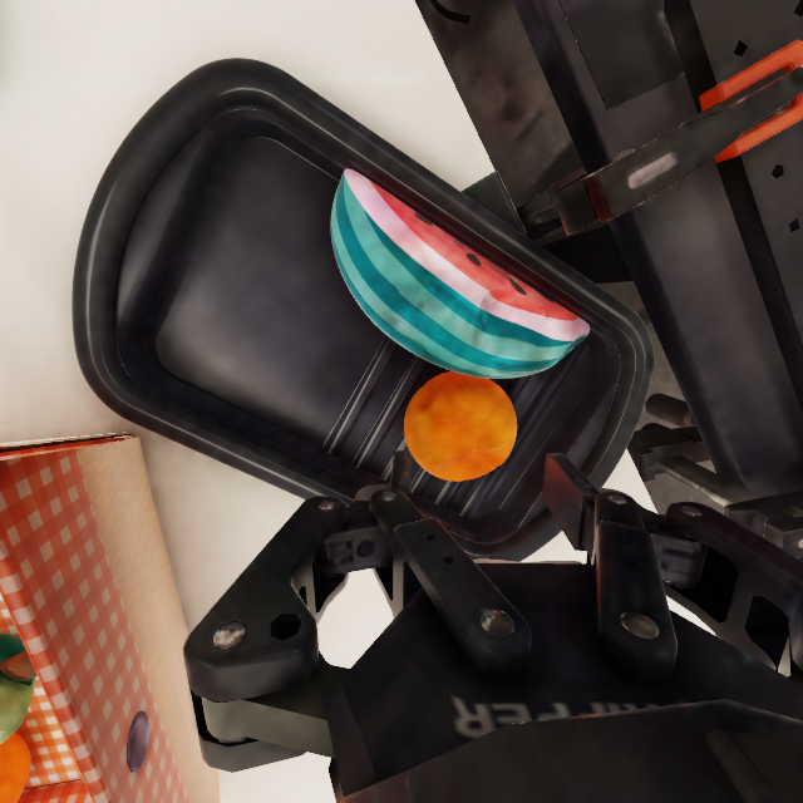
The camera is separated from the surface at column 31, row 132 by 17 cm.
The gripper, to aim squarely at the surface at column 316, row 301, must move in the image up.
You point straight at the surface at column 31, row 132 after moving 19 cm left and 14 cm up.
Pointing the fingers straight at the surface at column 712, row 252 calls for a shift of 11 cm right and 9 cm up.
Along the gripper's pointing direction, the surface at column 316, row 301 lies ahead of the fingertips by 4 cm.
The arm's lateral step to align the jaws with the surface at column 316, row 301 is 7 cm left.
